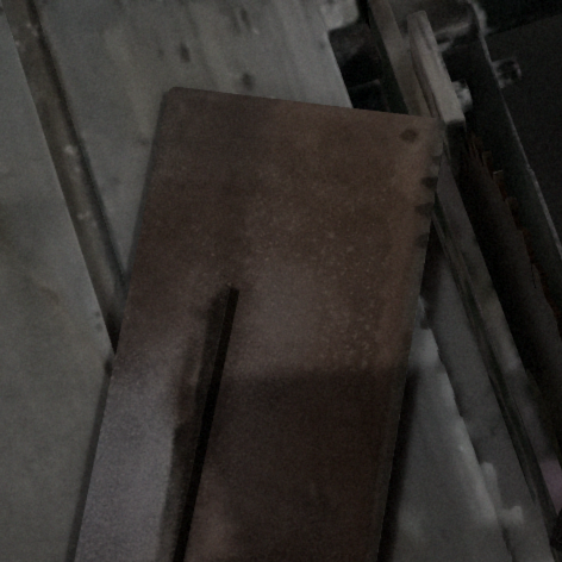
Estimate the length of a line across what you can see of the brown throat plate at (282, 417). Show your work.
Physical size ≈ 12.0 cm
Edges: (88, 493), (379, 539)
Size in the image = √((379 - 88)² + (539 - 493)²) = 295 px
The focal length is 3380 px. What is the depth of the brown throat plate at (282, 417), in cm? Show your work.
Distance = focal length · physical size / size in the image = 3380 · 12.0 / 295 = 137.5 cm
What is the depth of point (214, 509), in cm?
136.3
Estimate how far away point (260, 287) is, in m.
1.40
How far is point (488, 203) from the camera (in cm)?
140.8
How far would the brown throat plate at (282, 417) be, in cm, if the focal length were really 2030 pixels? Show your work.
Distance = focal length · physical size / size in the image = 2030 · 12.0 / 295 = 82.6 cm
